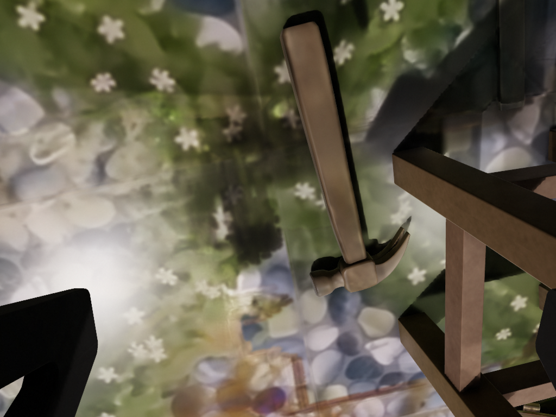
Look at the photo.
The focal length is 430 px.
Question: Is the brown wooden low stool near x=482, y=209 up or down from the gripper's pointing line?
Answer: It's down in the gripper's frame.

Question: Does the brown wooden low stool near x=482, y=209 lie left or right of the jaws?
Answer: I'm going with right.

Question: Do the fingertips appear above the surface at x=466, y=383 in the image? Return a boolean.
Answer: True.

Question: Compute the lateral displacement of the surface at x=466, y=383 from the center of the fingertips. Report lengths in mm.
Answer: About 167 mm to the right.

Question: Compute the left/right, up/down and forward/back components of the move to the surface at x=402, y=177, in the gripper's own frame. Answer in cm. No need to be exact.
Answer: Go 12 cm to the right, 7 cm down and 36 cm forward.

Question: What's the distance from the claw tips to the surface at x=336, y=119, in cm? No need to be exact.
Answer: That's about 36 cm.

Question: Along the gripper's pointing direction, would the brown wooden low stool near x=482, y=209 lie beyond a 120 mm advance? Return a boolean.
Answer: true

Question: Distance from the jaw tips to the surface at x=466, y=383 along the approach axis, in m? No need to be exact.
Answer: I'd say 0.25 m.

